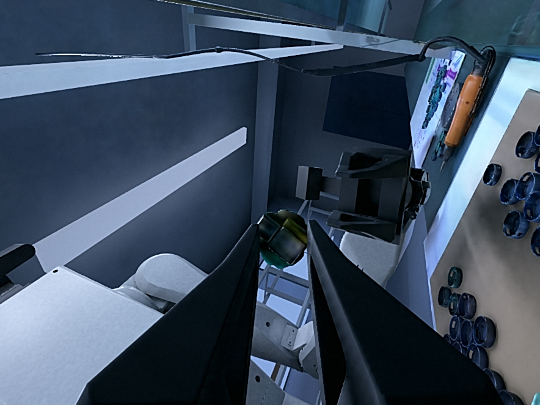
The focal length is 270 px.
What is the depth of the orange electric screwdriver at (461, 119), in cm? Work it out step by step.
True size: about 26.3 cm
Endpoints: (440, 172), (491, 46)
Size in the image = sqrt((491 - 440)^2 + (172 - 46)^2) = 136 px
Distance = focal length * true size / size in the image = 270 * 26.3 / 136 = 52.2 cm
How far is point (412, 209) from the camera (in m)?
0.374
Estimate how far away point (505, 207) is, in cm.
31.8
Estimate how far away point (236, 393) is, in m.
0.082
